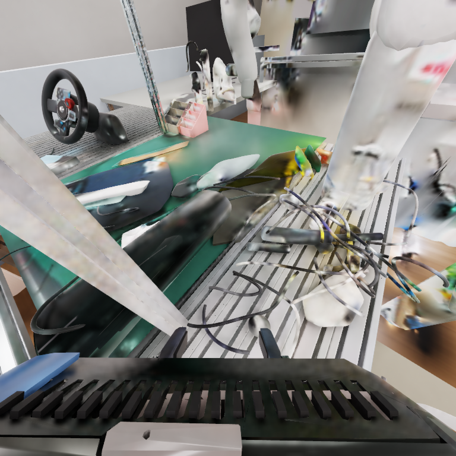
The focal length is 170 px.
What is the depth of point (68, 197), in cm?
9.3
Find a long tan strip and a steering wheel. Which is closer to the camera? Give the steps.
Long tan strip: at (134, 160), depth: about 67.9 cm
Steering wheel: at (105, 132), depth: about 78.3 cm
Depths: 67.9 < 78.3
Closer to the camera: long tan strip
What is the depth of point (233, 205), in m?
0.464
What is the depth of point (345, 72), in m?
1.267
